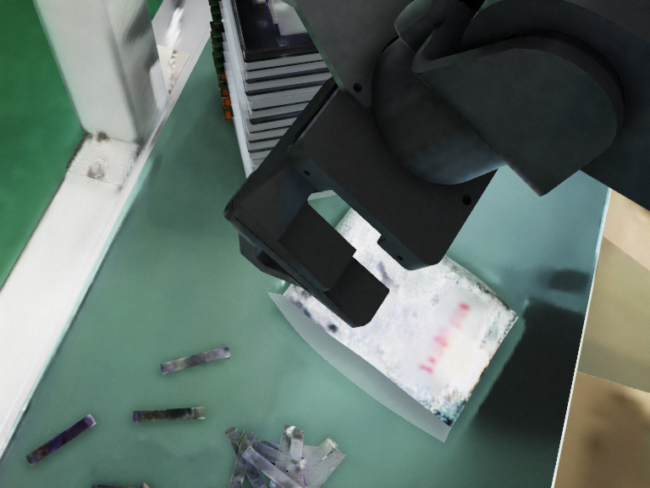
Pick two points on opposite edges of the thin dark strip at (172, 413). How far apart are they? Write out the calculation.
Real size ≈ 4.3 cm
Opposite edges: (133, 416), (204, 412)
Apparent size = √((204 - 133)² + (416 - 412)²) = 71 px
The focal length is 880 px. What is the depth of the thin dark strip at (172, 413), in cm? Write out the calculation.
Distance = focal length × real size / apparent size = 880 × 4.3 / 71 = 53.3 cm
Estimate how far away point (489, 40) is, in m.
0.235
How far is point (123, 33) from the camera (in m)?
0.539
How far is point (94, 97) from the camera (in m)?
0.590
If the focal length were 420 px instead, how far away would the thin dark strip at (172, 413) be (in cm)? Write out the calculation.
Distance = focal length × real size / apparent size = 420 × 4.3 / 71 = 25.4 cm
